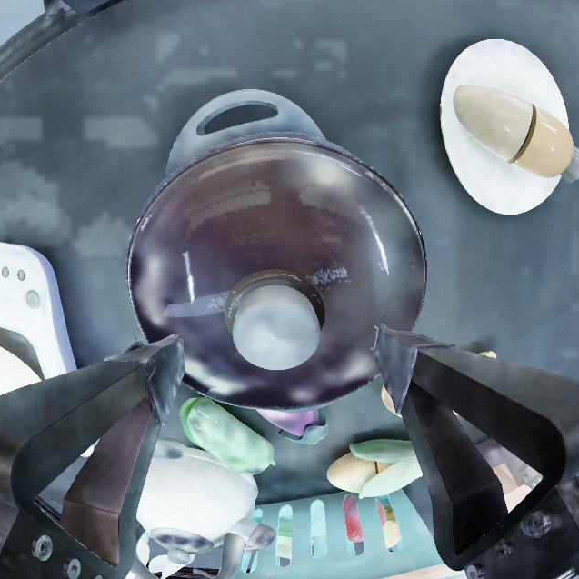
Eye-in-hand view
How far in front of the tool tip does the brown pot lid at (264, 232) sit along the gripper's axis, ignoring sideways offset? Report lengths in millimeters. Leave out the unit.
8
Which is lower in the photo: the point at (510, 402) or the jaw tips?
the point at (510, 402)
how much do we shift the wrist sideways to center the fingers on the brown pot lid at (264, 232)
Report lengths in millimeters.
left: 5
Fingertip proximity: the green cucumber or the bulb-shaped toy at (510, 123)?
green cucumber
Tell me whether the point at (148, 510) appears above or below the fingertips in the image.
below
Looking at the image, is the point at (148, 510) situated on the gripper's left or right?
left
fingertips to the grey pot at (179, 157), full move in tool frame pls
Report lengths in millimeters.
left: 36 / up: 56 / forward: 28
